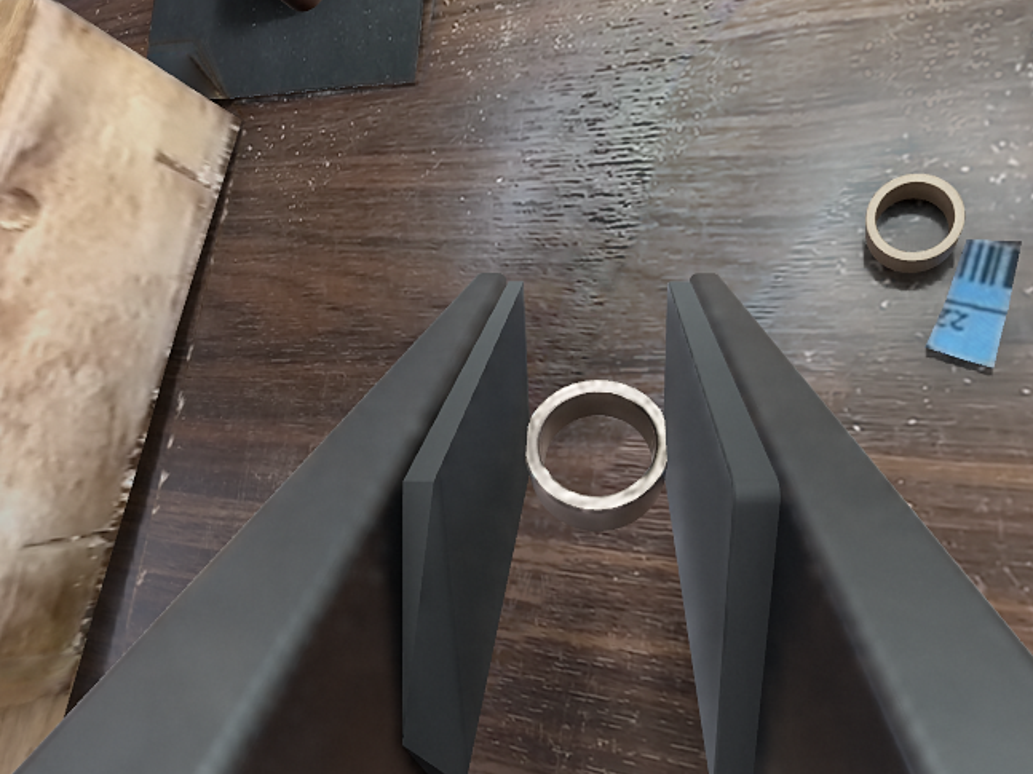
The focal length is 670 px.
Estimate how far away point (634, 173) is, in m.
0.190
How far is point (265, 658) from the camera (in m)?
0.029
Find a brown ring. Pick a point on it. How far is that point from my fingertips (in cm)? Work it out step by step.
Where the fingertips would meet: at (598, 375), depth ≈ 9.6 cm
Brown ring: at (626, 506), depth ≈ 9.0 cm
Forward = object depth - fingertip depth = 9.0 - 9.6 = -0.6 cm
Right of the fingertips ≈ 0.4 cm
Down from the fingertips ≈ 1.7 cm
Total distance = √(forward² + right² + down²) = √((-0.6)² + 0.4² + 1.7²) = 1.8 cm
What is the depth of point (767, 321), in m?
0.171
